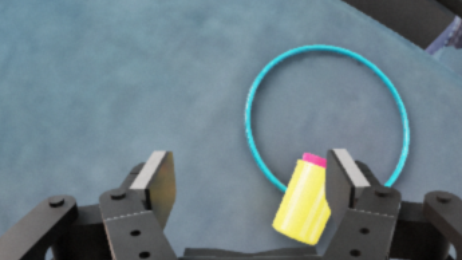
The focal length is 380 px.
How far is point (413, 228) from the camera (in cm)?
10.1
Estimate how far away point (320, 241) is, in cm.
27.9
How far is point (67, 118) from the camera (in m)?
0.286
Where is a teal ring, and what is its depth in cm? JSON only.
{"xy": [367, 63], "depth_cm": 33.2}
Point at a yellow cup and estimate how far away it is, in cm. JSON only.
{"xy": [300, 201], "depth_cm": 25.0}
